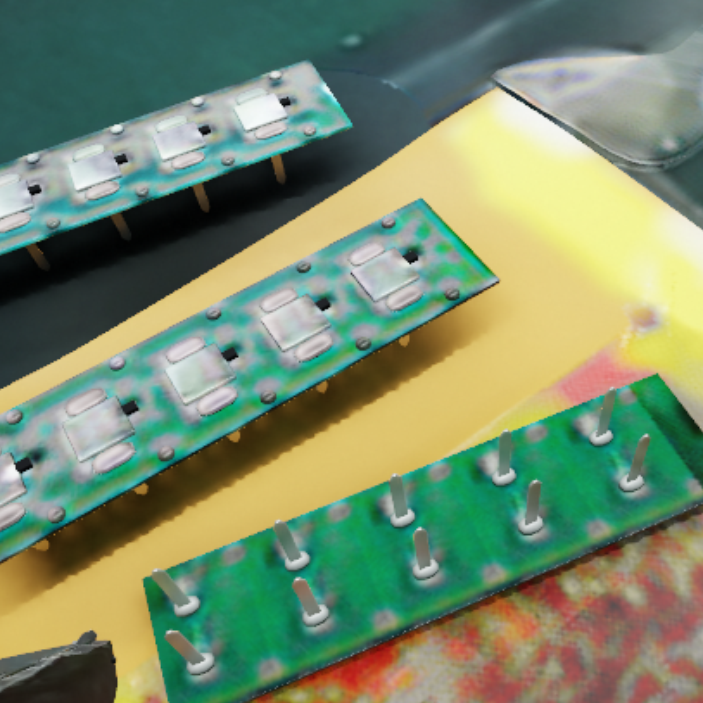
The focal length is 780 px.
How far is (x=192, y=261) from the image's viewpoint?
279 mm

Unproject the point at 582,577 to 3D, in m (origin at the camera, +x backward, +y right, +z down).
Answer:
(-0.193, 0.059, 0.058)

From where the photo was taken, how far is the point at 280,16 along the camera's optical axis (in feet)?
1.171

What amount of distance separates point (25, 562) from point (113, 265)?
109 mm

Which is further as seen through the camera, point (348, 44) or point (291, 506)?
point (348, 44)

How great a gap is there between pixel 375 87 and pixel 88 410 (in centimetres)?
18.3

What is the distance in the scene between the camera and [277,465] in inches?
8.95

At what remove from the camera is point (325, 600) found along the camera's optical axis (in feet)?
0.638

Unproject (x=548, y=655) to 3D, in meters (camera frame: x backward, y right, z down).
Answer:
(-0.182, 0.048, 0.074)

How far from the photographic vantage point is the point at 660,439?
20.9 cm

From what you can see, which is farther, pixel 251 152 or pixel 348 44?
pixel 348 44

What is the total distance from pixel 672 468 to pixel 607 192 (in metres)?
0.109

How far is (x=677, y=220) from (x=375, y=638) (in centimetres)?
17.0

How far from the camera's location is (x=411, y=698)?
0.180 meters

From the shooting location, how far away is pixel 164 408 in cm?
21.1

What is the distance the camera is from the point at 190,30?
0.358 m

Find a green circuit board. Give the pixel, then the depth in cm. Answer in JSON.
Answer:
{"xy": [384, 586], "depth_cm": 19.4}
